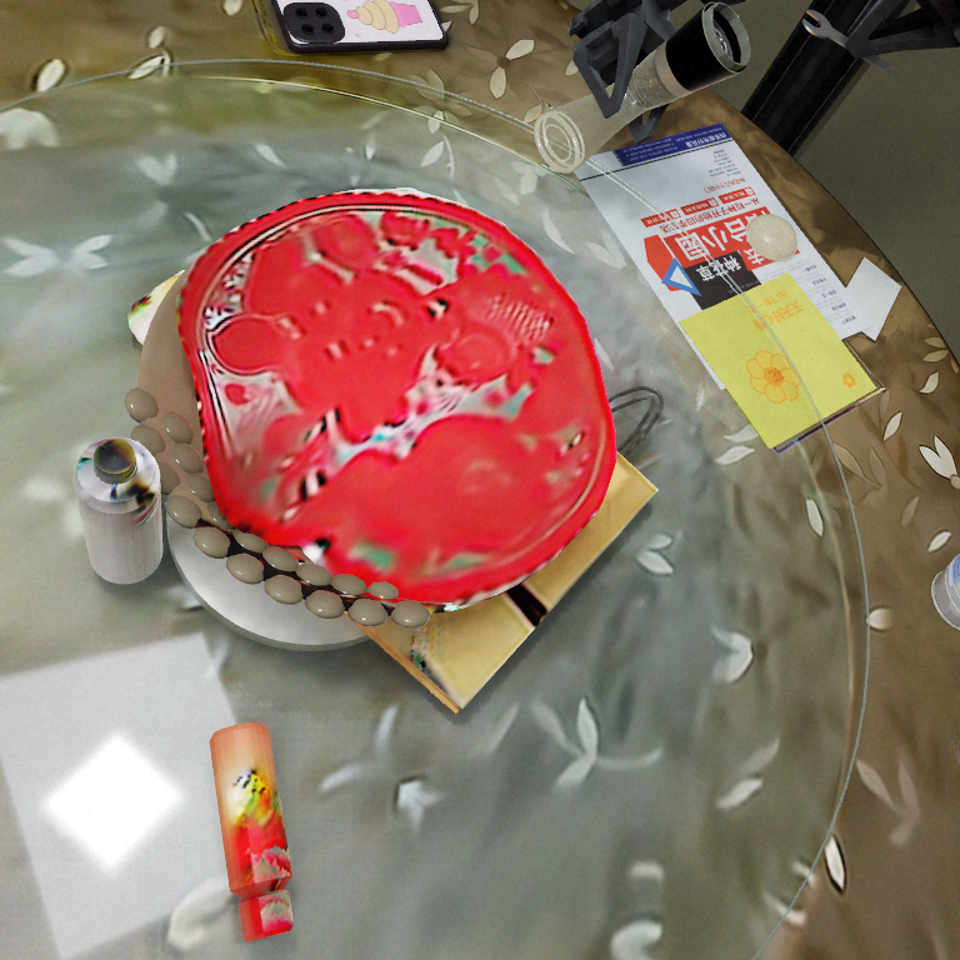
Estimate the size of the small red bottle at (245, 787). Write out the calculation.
Physical span: about 10.1 cm
Opposite edges: (235, 725), (263, 895)
Span in pixels = sqrt((263 - 235)^2 + (895 - 725)^2) = 172 px
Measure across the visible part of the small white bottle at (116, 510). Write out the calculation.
Physical span: about 4.6 cm
Opposite edges: (80, 513), (161, 507)
Span in pixels = sqrt((161 - 80)^2 + (513 - 507)^2) = 81 px
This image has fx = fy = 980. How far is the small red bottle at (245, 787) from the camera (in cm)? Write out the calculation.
Depth = focal length * physical span / span in pixels = 980 * 10.1 / 172 = 57.5 cm
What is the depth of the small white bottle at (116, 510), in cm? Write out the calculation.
Depth = focal length * physical span / span in pixels = 980 * 4.6 / 81 = 55.7 cm
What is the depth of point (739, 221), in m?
1.025
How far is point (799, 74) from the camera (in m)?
1.346
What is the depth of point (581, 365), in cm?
72.7
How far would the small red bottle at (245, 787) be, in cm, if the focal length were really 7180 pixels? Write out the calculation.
Depth = focal length * physical span / span in pixels = 7180 * 10.1 / 172 = 421.6 cm
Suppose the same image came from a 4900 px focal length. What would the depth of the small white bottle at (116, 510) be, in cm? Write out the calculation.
Depth = focal length * physical span / span in pixels = 4900 * 4.6 / 81 = 278.3 cm
